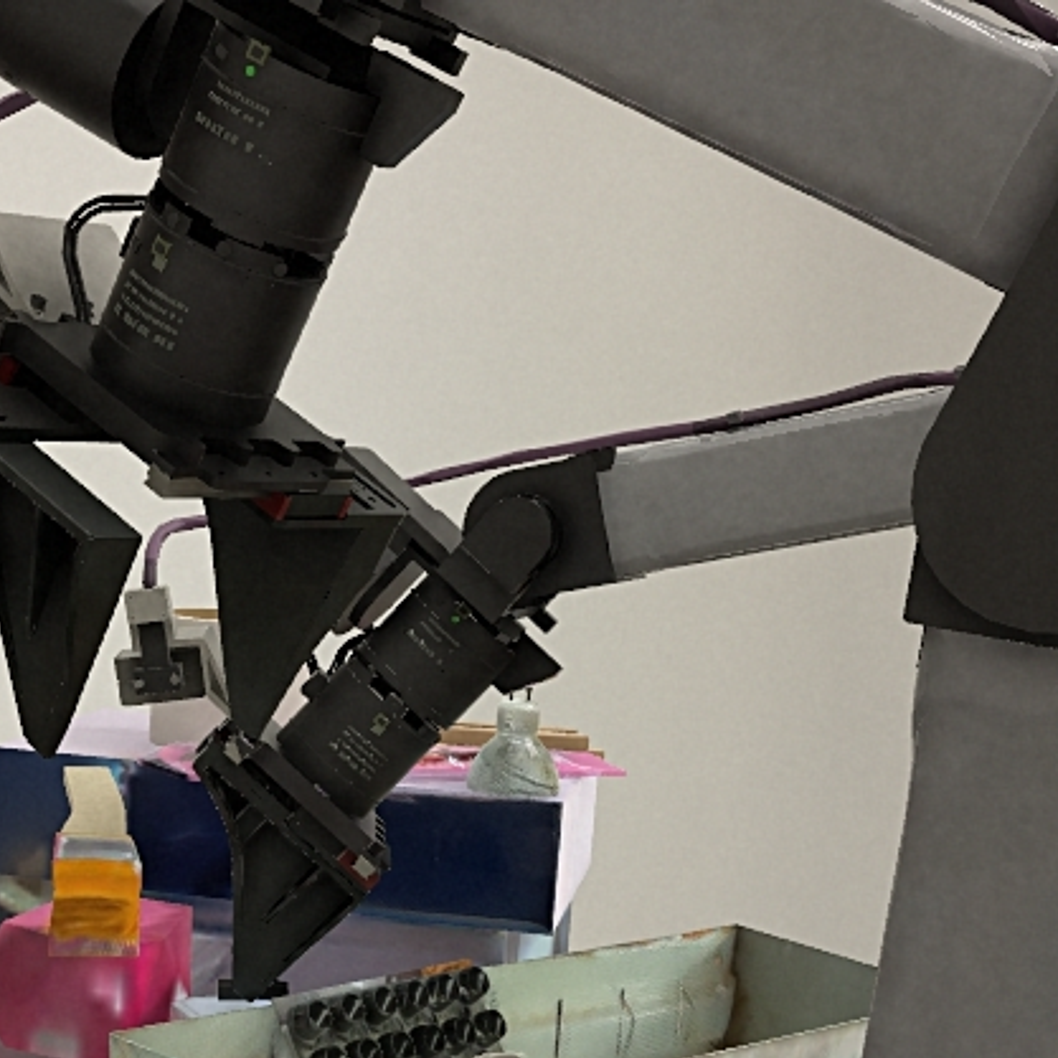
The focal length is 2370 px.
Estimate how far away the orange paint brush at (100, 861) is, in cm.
111.8
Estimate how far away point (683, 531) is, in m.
1.021
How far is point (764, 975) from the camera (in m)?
1.291
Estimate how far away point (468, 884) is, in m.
1.193
